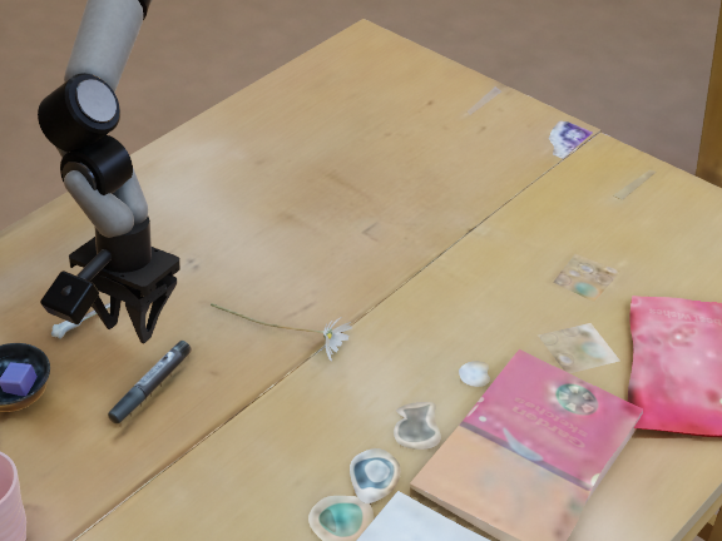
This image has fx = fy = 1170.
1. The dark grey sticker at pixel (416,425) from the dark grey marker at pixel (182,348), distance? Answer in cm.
28 cm.
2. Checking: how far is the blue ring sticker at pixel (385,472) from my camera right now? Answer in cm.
123 cm.
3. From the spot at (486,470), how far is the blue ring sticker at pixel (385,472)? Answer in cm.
11 cm.
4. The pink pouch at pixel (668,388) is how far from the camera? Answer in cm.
131 cm.
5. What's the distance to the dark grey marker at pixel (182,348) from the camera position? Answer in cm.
134 cm.
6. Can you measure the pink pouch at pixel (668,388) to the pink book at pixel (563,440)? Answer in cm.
15 cm.
